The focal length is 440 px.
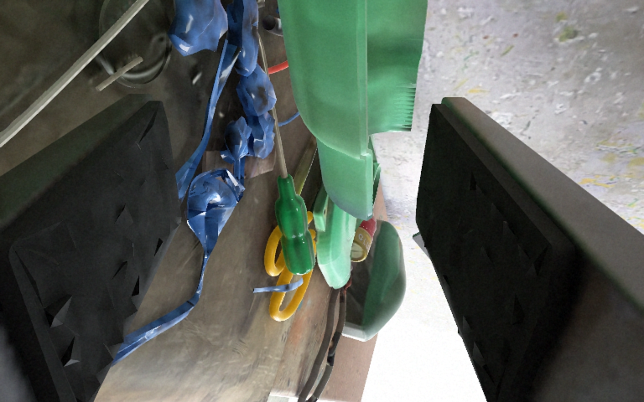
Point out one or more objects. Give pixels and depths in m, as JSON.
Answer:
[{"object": "crumpled blue tape", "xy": [199, 19], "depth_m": 0.168}, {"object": "long white wire", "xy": [138, 5], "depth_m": 0.151}, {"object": "green blower housing", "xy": [353, 55], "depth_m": 0.069}, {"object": "green handled screwdriver", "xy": [293, 229], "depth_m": 0.292}]

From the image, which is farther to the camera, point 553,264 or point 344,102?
point 344,102

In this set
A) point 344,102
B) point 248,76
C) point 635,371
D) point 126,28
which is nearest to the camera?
point 635,371

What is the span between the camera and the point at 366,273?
598 mm

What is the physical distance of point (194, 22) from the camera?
0.167m

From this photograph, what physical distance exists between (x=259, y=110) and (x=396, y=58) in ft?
0.415

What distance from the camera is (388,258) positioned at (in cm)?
62.5

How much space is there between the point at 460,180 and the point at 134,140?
45 mm

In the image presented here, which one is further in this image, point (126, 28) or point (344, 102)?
point (126, 28)

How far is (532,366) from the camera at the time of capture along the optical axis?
43 mm

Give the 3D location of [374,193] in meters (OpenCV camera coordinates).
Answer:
(0.054, -0.008, 0.450)

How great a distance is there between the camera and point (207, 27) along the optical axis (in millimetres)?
175

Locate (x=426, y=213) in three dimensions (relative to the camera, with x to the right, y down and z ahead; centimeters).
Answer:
(1.8, 0.2, 7.7)

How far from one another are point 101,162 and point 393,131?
0.092m

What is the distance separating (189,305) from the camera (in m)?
0.221

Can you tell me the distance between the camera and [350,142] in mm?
85

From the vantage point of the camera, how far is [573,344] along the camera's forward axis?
0.038 meters
